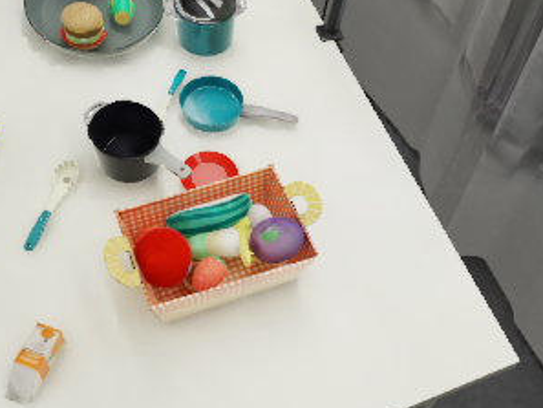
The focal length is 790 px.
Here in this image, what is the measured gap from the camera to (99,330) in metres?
1.194

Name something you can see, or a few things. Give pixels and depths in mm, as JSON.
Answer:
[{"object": "teal frying pan", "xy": [207, 94], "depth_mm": 1459}, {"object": "black pot", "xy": [139, 150], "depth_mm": 1375}, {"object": "toy juice carton", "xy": [26, 361], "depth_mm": 1117}, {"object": "teal pot", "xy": [222, 39], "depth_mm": 1482}]

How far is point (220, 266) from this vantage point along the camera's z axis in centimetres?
117.4

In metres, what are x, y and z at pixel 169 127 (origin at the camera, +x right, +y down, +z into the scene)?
(-0.178, -0.132, 1.415)

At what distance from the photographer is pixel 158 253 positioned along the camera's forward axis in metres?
1.144

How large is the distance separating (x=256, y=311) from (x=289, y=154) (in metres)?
0.313

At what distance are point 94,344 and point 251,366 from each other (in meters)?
0.236

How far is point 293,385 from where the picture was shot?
1.165 metres

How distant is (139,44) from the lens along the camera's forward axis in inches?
58.77

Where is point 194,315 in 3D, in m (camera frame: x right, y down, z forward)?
(-0.118, 0.174, 1.218)

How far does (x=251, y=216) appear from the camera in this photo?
122.3 centimetres

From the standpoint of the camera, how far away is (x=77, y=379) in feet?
3.772

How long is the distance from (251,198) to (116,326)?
11.63 inches

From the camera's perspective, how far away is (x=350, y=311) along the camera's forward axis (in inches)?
48.78

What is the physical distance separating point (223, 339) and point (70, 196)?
0.356 meters
